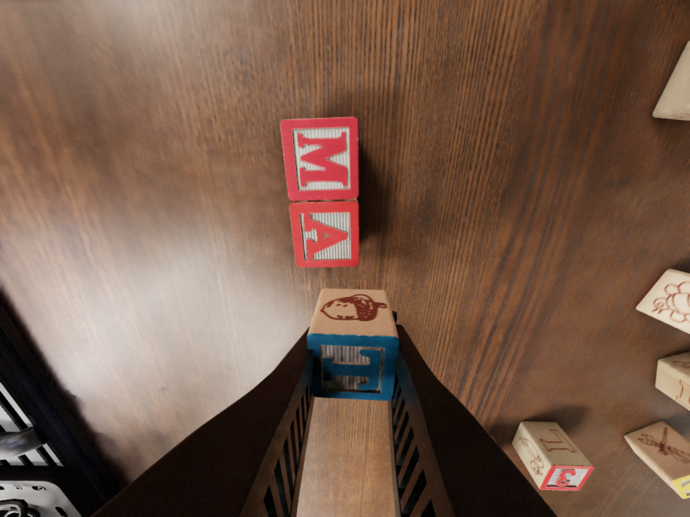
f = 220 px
further back: the surface at (156, 130) or the letter block at (359, 336)	The surface at (156, 130).
estimated depth of the wooden block at (548, 450)	16 cm.
camera-to-surface at (493, 221) distance	12 cm.
estimated depth of the surface at (151, 287)	14 cm.
the surface at (412, 312) farther than the surface at (359, 329) by	7 cm.
nearer to lens (the surface at (118, 30) / the surface at (7, 353))	The surface at (118, 30).
measured distance the wooden block at (548, 450) to the letter block at (359, 336)	21 cm.
